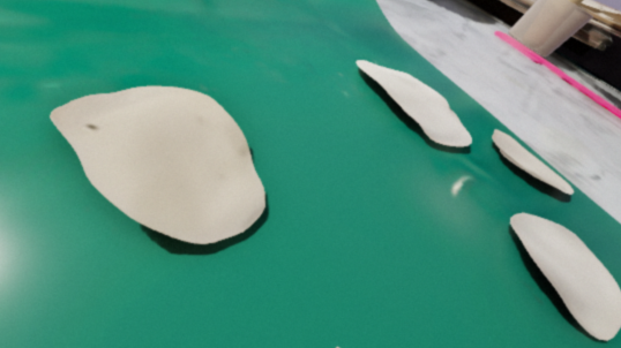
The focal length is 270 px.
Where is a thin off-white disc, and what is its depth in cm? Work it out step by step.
Position in the image: (197, 183)
Edges: (106, 197), (231, 118)
Apparent size = √((231 - 106)² + (197 - 118)²) = 148 px
Actual size ≈ 3.9 cm
Distance = focal length × actual size / apparent size = 270 × 3.9 / 148 = 7.1 cm
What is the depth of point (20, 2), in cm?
9.4
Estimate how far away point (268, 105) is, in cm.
10.5
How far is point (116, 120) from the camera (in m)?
0.065
